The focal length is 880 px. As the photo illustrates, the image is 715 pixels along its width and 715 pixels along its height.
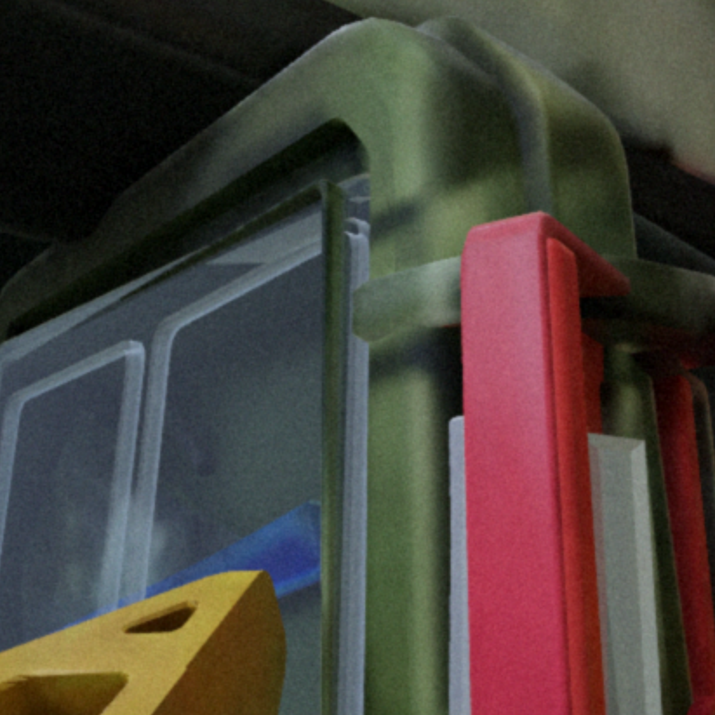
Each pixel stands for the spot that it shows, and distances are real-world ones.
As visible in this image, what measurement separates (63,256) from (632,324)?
137mm

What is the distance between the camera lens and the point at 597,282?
9.2 centimetres

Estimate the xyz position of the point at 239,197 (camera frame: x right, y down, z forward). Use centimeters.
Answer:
(-1.9, -2.7, 14.8)

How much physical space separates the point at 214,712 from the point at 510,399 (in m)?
0.039

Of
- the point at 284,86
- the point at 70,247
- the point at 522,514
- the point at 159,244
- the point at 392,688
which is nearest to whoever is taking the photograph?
the point at 522,514

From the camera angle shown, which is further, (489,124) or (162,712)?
(489,124)

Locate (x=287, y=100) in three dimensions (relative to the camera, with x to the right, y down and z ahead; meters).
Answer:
(-0.010, -0.039, 0.133)

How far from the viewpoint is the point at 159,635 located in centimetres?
8.3

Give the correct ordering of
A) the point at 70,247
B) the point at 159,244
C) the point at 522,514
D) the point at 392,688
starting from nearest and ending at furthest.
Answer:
the point at 522,514 → the point at 392,688 → the point at 159,244 → the point at 70,247

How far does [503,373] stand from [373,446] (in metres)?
0.031

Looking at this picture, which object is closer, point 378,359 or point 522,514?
point 522,514

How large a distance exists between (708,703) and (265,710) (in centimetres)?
5.1

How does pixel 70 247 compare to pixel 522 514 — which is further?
pixel 70 247

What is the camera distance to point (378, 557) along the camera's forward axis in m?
0.100

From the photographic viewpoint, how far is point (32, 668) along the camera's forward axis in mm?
80

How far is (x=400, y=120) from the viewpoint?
11.0 centimetres

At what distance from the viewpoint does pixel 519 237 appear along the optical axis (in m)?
0.078

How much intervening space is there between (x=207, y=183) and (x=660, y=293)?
0.266 ft

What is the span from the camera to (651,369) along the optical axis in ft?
0.371

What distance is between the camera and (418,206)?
4.17 inches

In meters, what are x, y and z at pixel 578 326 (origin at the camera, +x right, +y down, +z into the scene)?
(0.020, -0.003, 0.078)

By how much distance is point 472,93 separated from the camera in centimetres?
11.2

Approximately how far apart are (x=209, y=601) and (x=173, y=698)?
1.5cm
